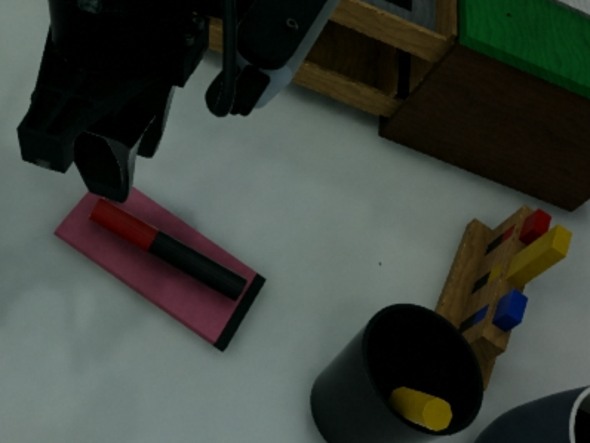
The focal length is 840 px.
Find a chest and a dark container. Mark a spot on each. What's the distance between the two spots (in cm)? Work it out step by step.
Chest: pixel (528, 94), depth ≈ 54.9 cm
Dark container: pixel (411, 348), depth ≈ 46.6 cm
Offset across the image ≈ 18.0 cm
Depth offset = 54.9 − 46.6 = 8.3 cm
Straight-line distance = √(offset across the image² + depth offset²) = √(18.0² + 8.3²) = 19.8 cm
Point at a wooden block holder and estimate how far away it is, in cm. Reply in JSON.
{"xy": [478, 262], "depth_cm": 56.0}
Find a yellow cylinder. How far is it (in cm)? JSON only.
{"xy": [417, 405], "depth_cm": 39.0}
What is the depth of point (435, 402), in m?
0.384
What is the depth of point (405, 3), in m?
0.570
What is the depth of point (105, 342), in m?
0.450
